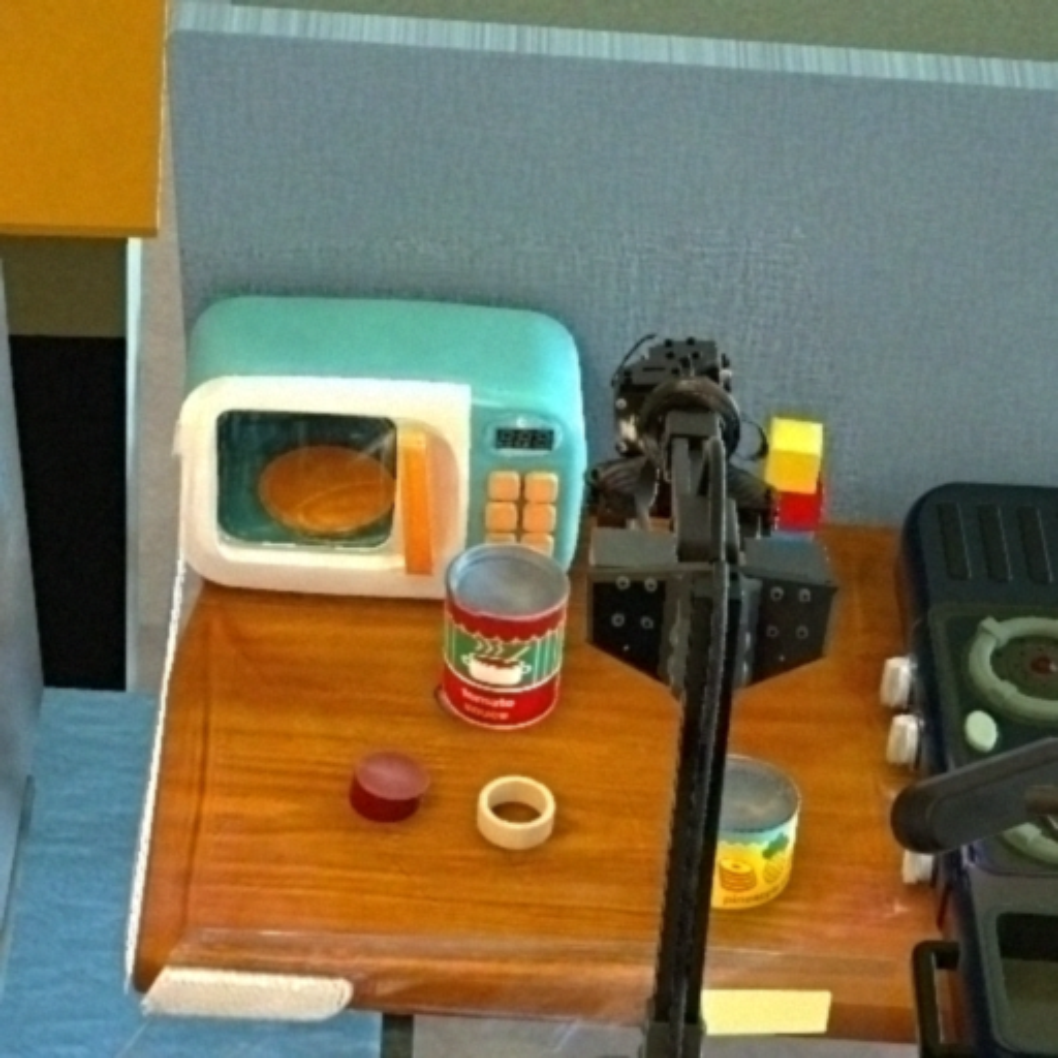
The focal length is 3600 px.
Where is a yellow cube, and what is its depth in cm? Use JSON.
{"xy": [802, 457], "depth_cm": 202.9}
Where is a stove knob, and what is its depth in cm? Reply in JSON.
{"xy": [895, 689], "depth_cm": 202.3}
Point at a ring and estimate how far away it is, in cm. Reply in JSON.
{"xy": [499, 794], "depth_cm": 195.2}
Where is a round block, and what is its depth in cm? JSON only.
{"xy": [375, 788], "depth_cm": 193.5}
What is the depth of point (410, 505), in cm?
202.1
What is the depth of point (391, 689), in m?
2.02
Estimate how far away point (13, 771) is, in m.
2.26
